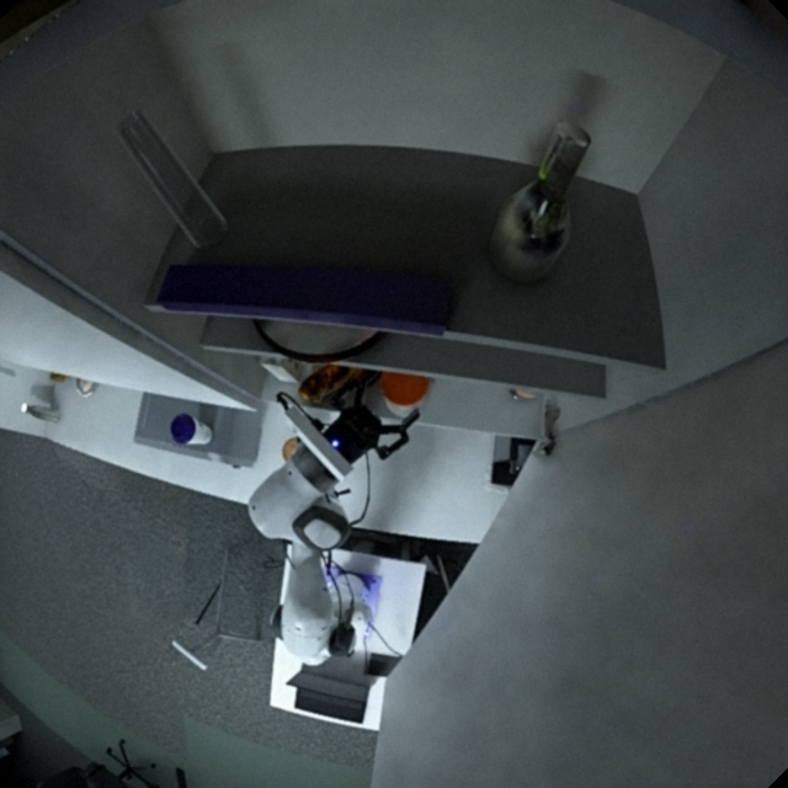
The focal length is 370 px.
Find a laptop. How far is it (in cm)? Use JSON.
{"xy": [315, 687], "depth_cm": 115.4}
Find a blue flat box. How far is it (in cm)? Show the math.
Pixel: (269, 291)
Endpoints: (300, 320), (305, 267)
Apparent size = sqrt((305 - 300)**2 + (320 - 267)**2) = 53 px
True size ~ 4.8 cm
Distance = focal length * true size / apparent size = 370 * 4.8 / 53 = 33.5 cm
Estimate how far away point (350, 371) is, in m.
0.690
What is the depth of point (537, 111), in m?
0.292
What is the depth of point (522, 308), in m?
0.326
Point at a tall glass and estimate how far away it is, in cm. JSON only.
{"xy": [180, 190], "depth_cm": 27.3}
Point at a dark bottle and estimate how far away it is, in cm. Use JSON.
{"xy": [543, 230], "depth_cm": 26.2}
